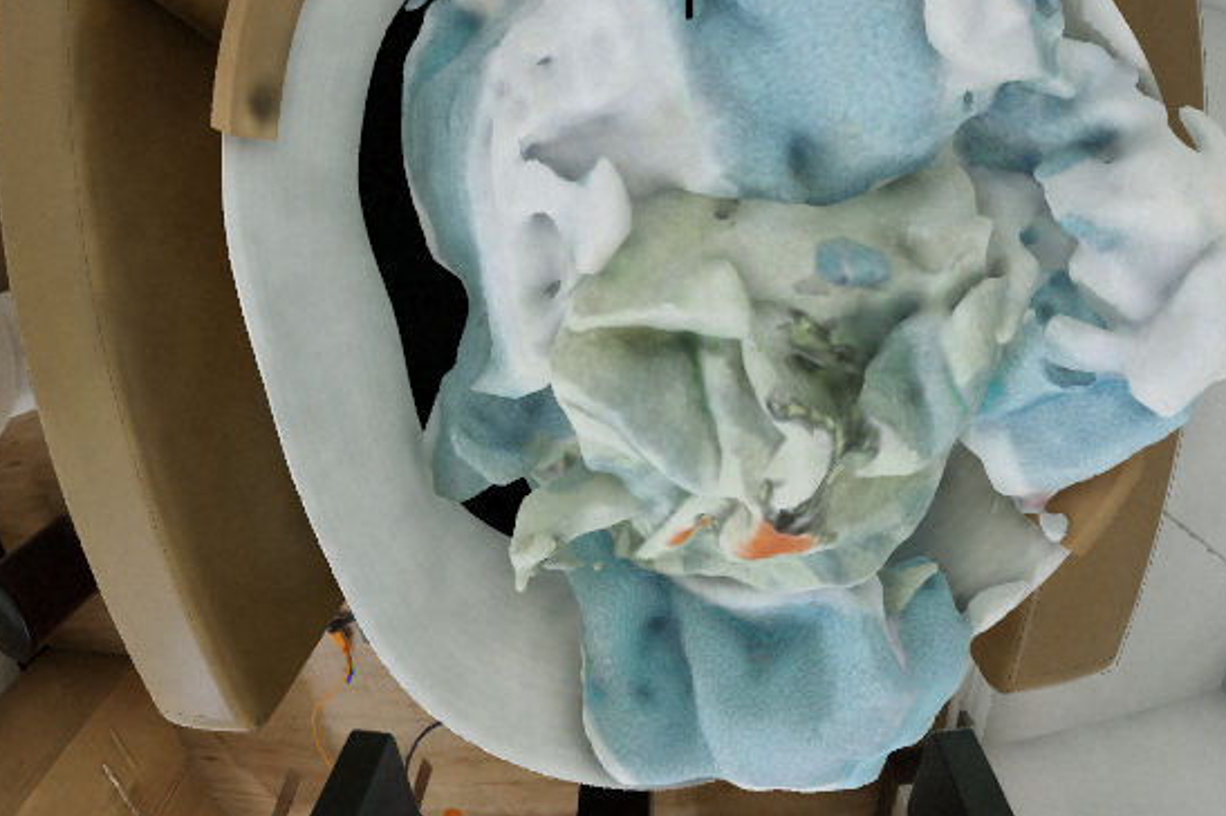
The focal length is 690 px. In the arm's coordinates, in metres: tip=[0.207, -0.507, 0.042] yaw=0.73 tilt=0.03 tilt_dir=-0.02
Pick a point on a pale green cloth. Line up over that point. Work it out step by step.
Pale green cloth: at (709, 379)
Going straight down, the gripper lands at: (656, 465)
Offset right in the picture ≈ 0.016 m
Offset up in the picture ≈ 0.033 m
Picture right, in the arm's axes = (cos(yaw), sin(yaw)) = (cos(0.73), sin(0.73)) = (0.745, 0.667)
Picture up, in the arm's axes = (-sin(yaw), cos(yaw)) = (-0.667, 0.745)
Move = offset right × picture right + offset up × picture up = 0.016 × (0.745, 0.667) + 0.033 × (-0.667, 0.745) = (-0.010, 0.035) m
Target = tip + move = (0.207, -0.507) + (-0.010, 0.035) = (0.197, -0.472) m
Distance to move = √((-0.010)² + 0.035²) = 0.036 m
Lined up to begin with (within 0.02 m)? 0.036 ≥ 0.02, so no
